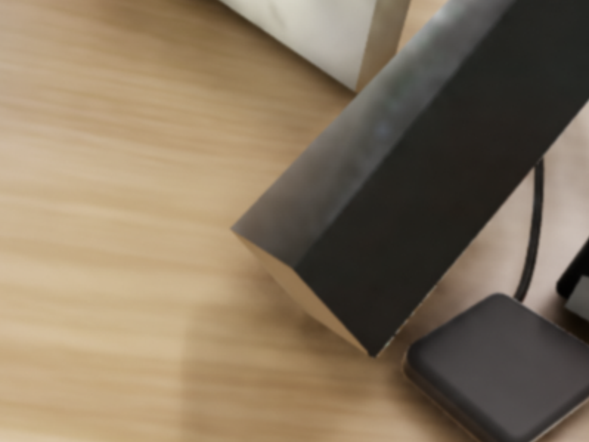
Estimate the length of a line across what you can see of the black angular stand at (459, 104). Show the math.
Actual span ≈ 3.7 cm
Edge pixels: (397, 53), (534, 166)
Span in the image = sqrt((534 - 397)^2 + (166 - 53)^2) = 178 px
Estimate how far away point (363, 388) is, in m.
0.192
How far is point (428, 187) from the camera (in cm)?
15.8
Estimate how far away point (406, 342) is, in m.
0.199
